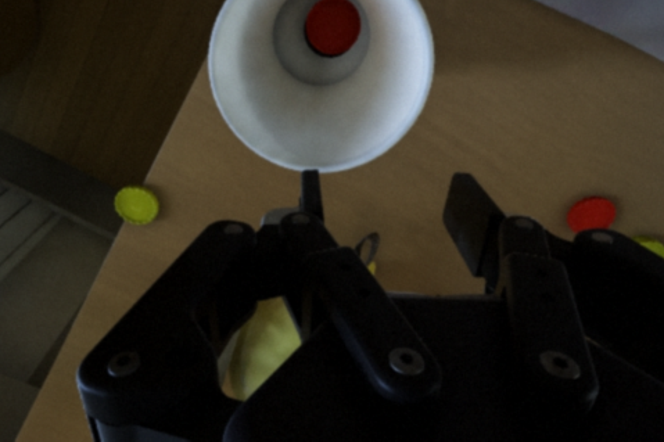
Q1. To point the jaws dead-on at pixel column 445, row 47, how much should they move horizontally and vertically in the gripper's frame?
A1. 59 mm right / 34 mm up.

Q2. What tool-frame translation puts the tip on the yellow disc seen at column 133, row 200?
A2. 159 mm left / 78 mm down / 142 mm forward.

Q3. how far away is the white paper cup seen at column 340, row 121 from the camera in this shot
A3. 238 mm.

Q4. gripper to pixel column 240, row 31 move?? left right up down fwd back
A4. 59 mm left / 52 mm up / 59 mm forward.

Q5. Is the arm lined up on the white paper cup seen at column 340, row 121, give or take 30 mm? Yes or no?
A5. Yes.

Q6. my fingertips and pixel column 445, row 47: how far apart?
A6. 154 mm.

